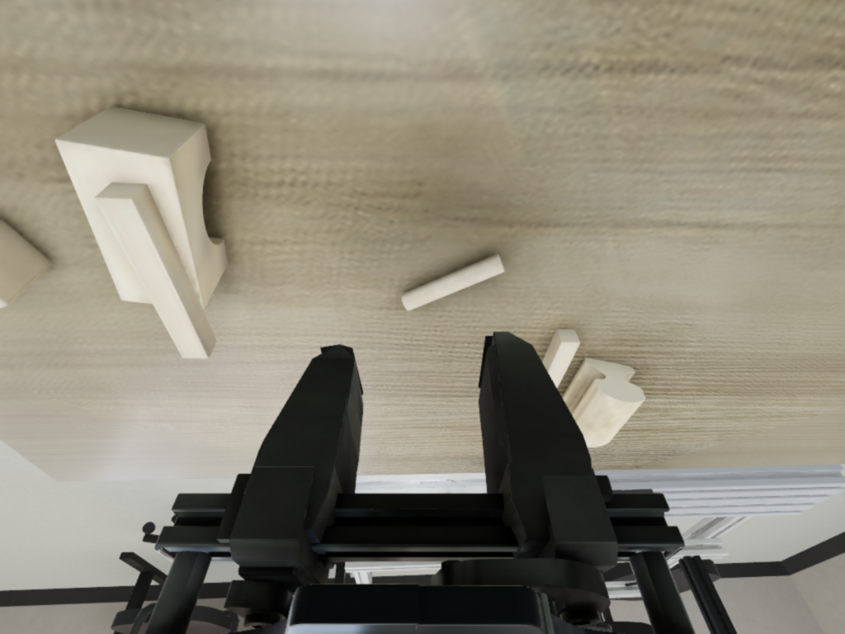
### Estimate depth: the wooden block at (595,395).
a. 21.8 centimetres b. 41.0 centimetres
a

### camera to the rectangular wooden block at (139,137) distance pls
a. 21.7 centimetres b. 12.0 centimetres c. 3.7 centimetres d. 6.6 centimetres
b

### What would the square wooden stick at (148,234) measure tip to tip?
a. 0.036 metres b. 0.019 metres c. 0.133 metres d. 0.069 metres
d

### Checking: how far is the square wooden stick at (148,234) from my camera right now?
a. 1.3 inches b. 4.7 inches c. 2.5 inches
b

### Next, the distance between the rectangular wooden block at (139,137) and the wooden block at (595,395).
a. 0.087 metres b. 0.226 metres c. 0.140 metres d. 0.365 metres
b

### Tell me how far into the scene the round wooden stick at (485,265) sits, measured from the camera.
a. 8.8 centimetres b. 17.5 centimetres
b

